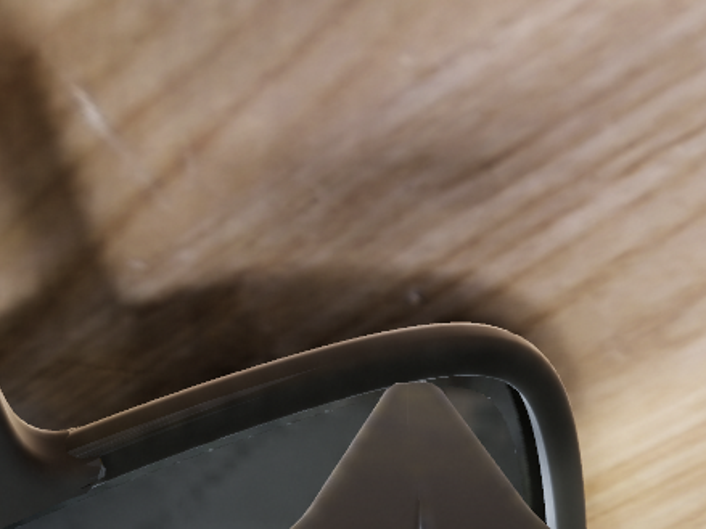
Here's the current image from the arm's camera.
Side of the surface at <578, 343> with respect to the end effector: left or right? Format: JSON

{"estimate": "right"}

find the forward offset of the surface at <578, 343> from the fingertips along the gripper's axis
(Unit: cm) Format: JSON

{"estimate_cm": 8.1}

